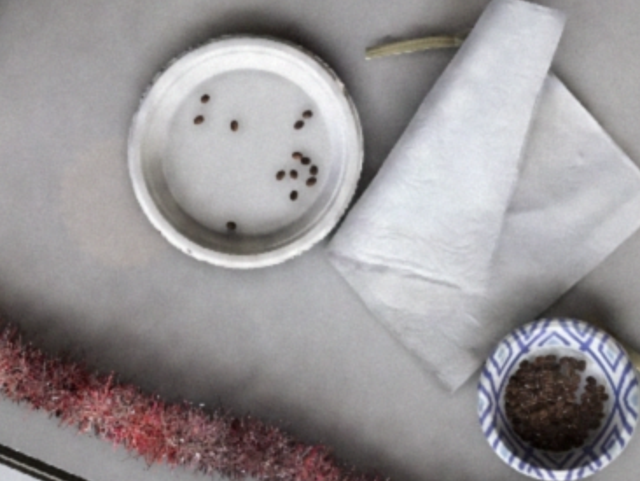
Prompt: What's the distance to the utensil at [396, 49] from the camera position?
Response: 1.93 m

Prompt: Please report the distance between the lens and the white folded paper towel at [464, 231].
Response: 1.91 m

Prompt: Compute the depth of the spot at [236, 320] in camera coordinates.
Response: 1.94 m

Prompt: Find the depth of the spot at [30, 7].
Response: 1.97 m

Prompt: Give me the range from the camera to the spot at [273, 249].
Response: 1.92 m

Prompt: How far away from the viewer does the spot at [569, 242] sit?
Response: 1.92 m

Prompt: What's the camera's distance to the white plate at [175, 182]?
Response: 1.95 m

